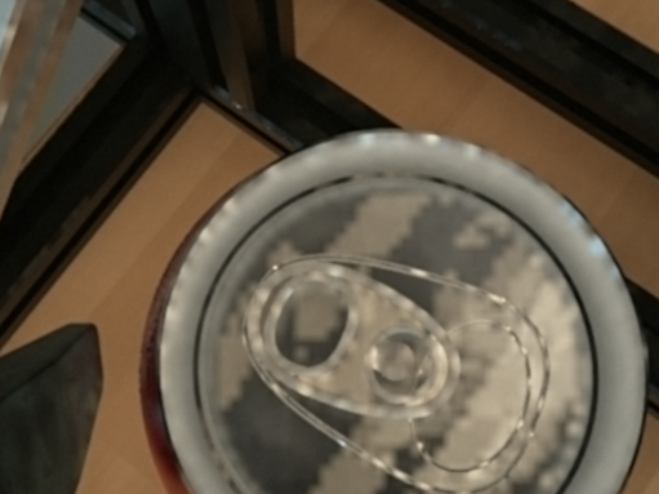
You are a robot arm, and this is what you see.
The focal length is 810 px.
* **end effector approach offset of the point at 195,39:** 9 centimetres.
* **the point at 195,39 L/R of the gripper:** Left.
